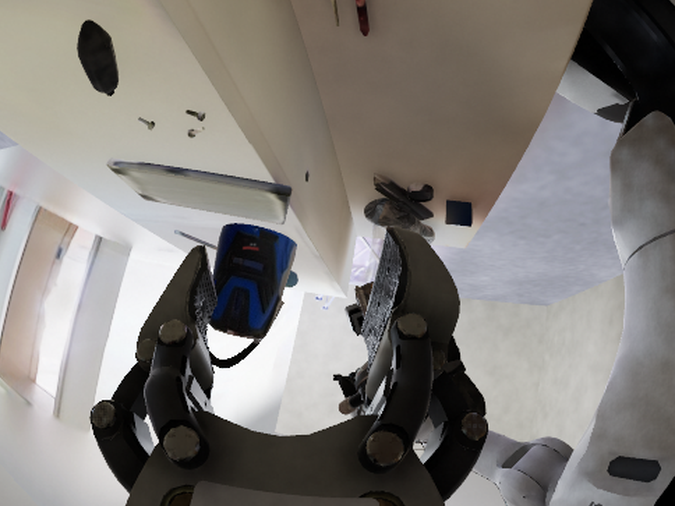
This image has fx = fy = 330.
fingertip advance needed to reach the small red rod: 203 mm.
the blue rounded cylinder @ <243, 299> left-right offset from the gripper axis: 61 mm left.
the small red rod left/right of gripper: Right.
the black elongated pod @ <98, 60> horizontal side vs hand: Left.
the grey rectangular slab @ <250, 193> horizontal side vs hand: Left.
the point at <198, 202> distance to camera: 308 mm.
